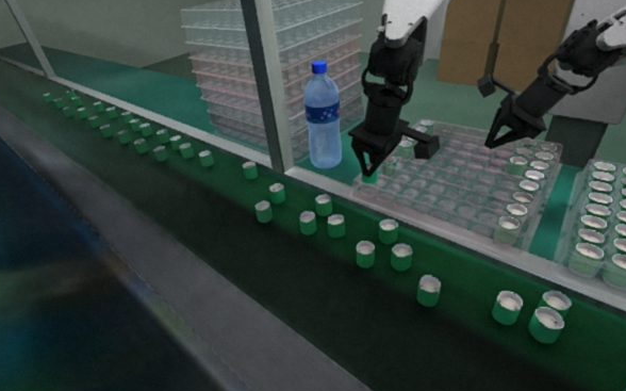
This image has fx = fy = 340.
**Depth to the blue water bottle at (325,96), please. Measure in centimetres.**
About 68.4 cm

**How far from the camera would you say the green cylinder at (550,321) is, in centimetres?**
About 44.3 cm

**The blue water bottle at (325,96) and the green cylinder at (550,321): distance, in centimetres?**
About 51.0 cm

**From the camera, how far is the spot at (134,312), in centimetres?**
About 53.0 cm

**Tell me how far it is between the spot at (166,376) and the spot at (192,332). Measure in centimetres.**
About 6.4 cm

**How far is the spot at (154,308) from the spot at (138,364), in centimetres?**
About 9.1 cm

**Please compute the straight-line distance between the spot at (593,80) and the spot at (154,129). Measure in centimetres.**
About 113.0 cm

